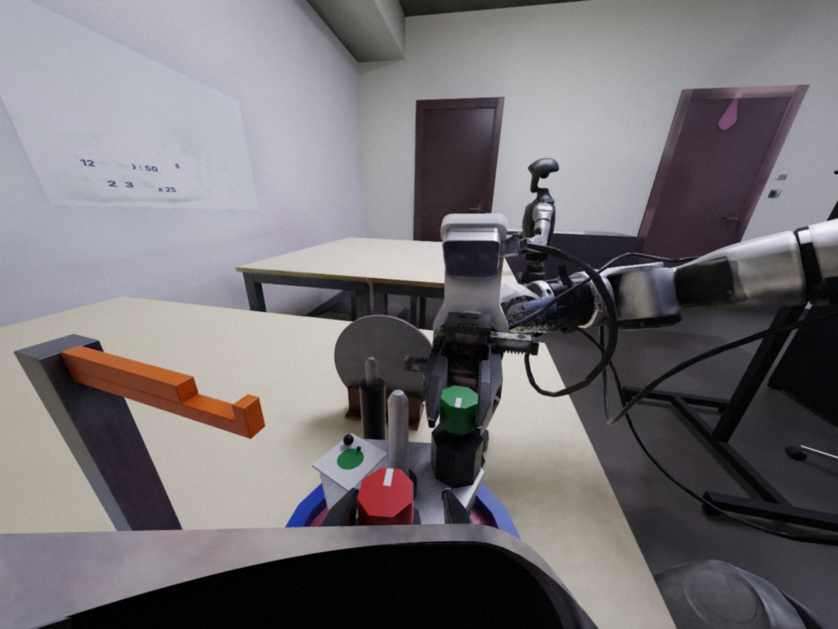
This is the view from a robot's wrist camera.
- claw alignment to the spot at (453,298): Right 3.8 cm and up 6.0 cm.
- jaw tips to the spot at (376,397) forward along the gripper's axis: 11.4 cm.
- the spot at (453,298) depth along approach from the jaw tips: 15.0 cm.
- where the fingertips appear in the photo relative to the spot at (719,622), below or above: Above.
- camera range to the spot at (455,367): 22.9 cm.
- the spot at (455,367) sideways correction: Right 3.7 cm.
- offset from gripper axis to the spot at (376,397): Left 3.0 cm and down 1.8 cm.
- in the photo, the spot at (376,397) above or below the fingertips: Above.
